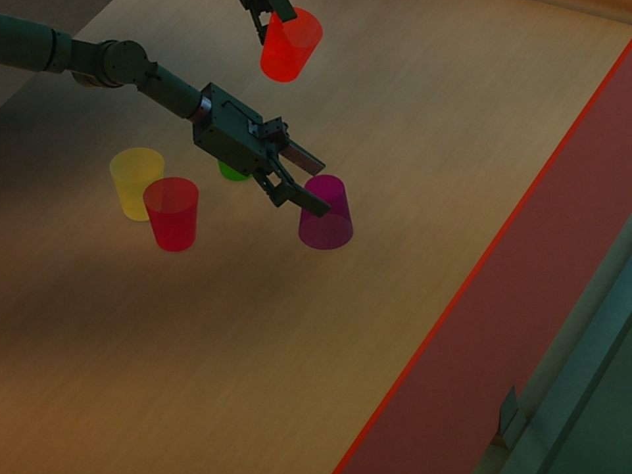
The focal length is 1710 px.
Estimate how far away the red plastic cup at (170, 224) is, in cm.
240.3
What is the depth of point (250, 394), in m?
2.186
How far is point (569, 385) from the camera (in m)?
2.104
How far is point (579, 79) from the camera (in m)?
2.610
